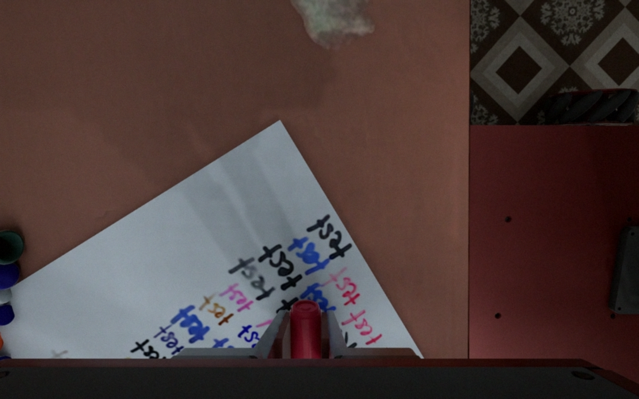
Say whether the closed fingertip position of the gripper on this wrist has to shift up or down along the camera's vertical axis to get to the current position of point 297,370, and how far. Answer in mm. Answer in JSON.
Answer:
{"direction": "up", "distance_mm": 29}

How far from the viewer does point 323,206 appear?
17.3 centimetres

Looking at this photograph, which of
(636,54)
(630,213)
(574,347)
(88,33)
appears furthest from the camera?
(636,54)

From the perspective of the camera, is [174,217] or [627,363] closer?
[174,217]

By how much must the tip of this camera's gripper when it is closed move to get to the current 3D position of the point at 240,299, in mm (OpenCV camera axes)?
(-38, -14, 12)

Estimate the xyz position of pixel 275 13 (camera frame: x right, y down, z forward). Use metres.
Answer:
(-0.021, -0.091, 0.159)

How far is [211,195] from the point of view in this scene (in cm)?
17.2

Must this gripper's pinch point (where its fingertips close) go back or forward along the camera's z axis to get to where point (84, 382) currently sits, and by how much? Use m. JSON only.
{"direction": "back", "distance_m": 0.096}

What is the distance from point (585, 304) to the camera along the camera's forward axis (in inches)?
24.90

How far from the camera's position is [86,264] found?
0.179 metres

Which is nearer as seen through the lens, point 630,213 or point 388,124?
point 388,124

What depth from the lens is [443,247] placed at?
0.179 metres

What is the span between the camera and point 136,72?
163 millimetres

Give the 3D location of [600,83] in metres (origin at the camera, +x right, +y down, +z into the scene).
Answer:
(0.775, -0.322, 0.891)

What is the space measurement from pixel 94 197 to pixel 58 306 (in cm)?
6.8

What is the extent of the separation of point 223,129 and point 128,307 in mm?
115

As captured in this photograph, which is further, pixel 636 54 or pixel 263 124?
pixel 636 54

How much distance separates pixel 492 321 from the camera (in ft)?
2.095

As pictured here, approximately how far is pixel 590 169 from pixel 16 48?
0.772 metres

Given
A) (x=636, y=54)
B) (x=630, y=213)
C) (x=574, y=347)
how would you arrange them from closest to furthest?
1. (x=630, y=213)
2. (x=574, y=347)
3. (x=636, y=54)

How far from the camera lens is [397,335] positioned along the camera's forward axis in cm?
18.6

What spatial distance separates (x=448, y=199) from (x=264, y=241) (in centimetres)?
10.2

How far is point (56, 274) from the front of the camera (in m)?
0.180

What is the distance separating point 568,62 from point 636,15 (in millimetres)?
204

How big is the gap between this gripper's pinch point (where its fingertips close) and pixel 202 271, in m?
0.067

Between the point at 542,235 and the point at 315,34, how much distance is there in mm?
633

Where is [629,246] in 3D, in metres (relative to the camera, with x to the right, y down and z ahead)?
(0.573, 0.086, 0.596)
